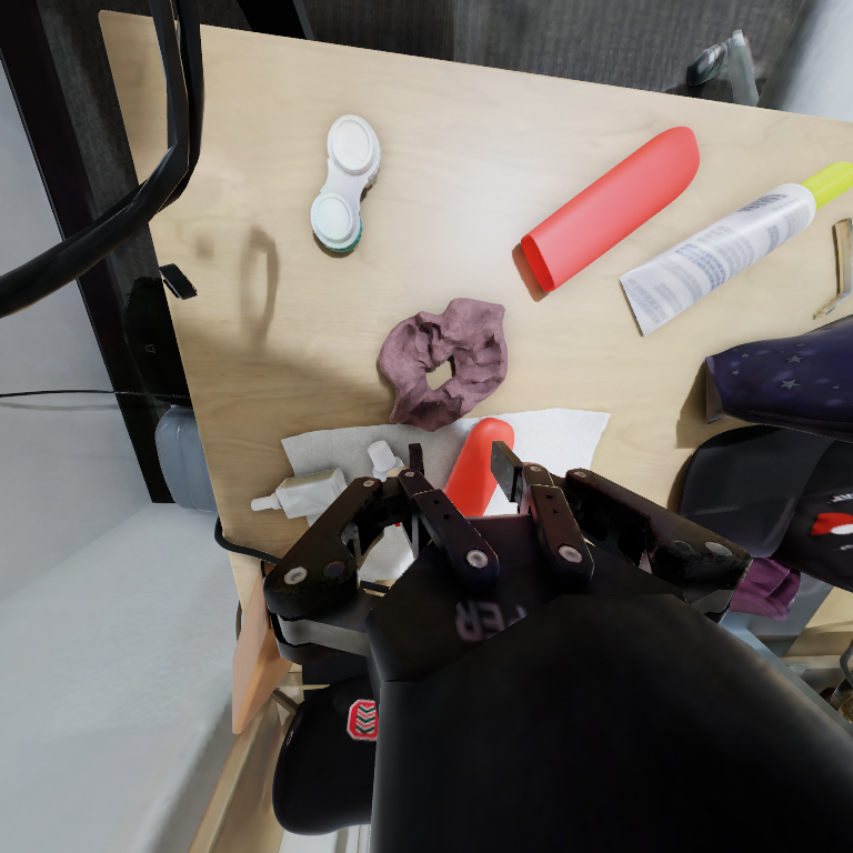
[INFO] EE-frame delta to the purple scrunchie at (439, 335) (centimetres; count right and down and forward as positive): -1, -7, 4
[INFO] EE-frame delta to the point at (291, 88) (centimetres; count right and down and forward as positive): -9, -21, 6
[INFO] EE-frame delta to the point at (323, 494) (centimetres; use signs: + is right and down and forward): -10, 5, 4
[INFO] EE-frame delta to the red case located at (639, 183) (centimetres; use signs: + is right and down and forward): 12, -16, 4
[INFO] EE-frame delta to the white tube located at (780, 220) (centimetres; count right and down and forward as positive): 21, -14, 3
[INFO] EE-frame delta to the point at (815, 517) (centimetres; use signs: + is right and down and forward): 34, 8, 2
